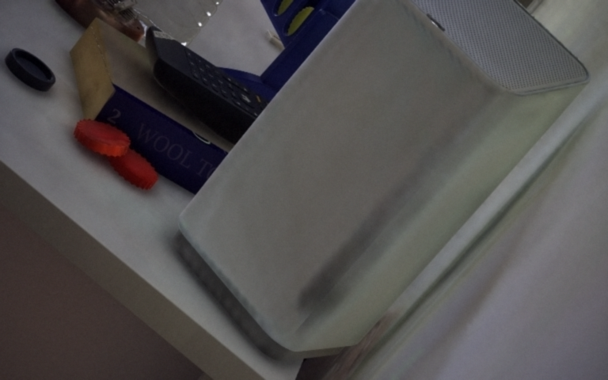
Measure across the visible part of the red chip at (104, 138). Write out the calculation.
Physical size ≈ 3.3 cm
Endpoints: (75, 127), (128, 147)
Apparent size = √((128 - 75)² + (147 - 127)²) = 57 px
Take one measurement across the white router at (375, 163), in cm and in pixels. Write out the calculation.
Physical size ≈ 12.8 cm
Endpoints: (285, 83), (455, 234)
Apparent size = √((455 - 285)² + (234 - 83)²) = 227 px
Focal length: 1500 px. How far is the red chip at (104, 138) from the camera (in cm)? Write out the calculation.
Depth = focal length · physical size / apparent size = 1500 · 3.3 / 57 = 86.8 cm
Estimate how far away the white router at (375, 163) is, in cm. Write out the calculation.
Depth = focal length · physical size / apparent size = 1500 · 12.8 / 227 = 84.6 cm
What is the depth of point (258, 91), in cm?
113.3
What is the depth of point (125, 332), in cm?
82.9
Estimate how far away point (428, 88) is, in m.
0.758
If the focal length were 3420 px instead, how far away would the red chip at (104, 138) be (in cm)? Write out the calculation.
Depth = focal length · physical size / apparent size = 3420 · 3.3 / 57 = 198.0 cm
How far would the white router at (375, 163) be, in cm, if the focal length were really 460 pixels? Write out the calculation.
Depth = focal length · physical size / apparent size = 460 · 12.8 / 227 = 25.9 cm
